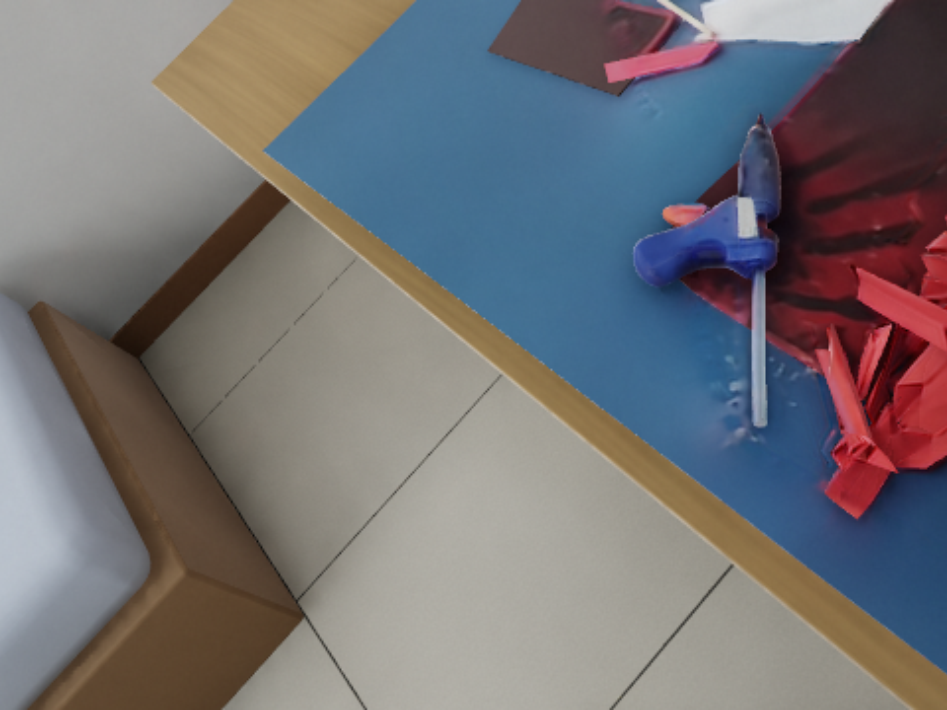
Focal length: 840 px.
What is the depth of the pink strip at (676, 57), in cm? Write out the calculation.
Physical size ≈ 9.4 cm
Opposite edges: (607, 73), (716, 49)
Apparent size = sqrt((716 - 607)^2 + (73 - 49)^2) = 112 px
Distance = focal length * physical size / apparent size = 840 * 9.4 / 112 = 70.5 cm
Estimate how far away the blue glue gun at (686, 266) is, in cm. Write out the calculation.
Physical size ≈ 8.8 cm
Opposite edges: (633, 263), (767, 271)
Apparent size = sqrt((767 - 633)^2 + (271 - 263)^2) = 134 px
Distance = focal length * physical size / apparent size = 840 * 8.8 / 134 = 55.2 cm
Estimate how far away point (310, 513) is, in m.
1.685
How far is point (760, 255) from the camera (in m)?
0.512
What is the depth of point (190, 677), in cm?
144.6
